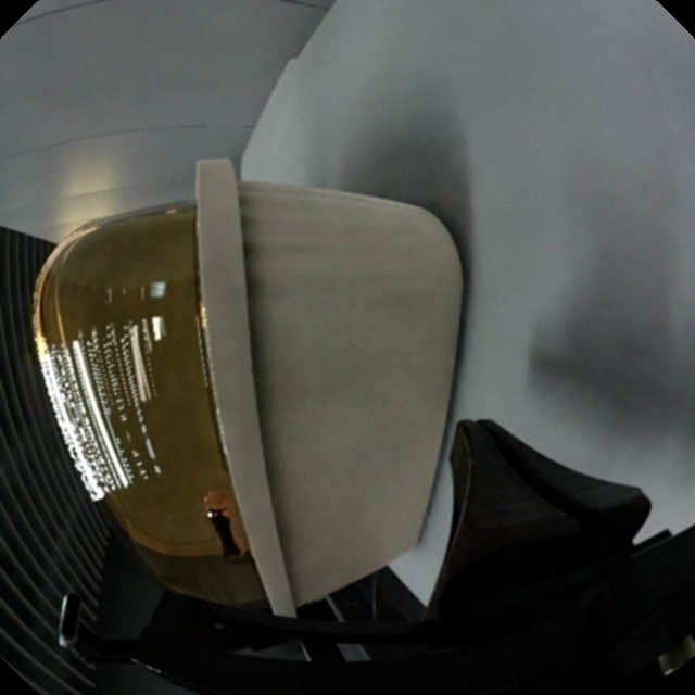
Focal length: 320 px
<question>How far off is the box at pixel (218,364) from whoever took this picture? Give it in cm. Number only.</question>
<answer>10.1</answer>
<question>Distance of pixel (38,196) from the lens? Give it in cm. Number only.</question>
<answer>59.7</answer>
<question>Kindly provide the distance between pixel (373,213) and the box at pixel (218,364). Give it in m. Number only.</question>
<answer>0.100</answer>
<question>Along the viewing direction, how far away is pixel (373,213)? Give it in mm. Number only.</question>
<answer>146</answer>
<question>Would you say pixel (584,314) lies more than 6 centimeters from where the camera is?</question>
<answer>yep</answer>
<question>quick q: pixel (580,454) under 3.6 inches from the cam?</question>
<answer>nope</answer>
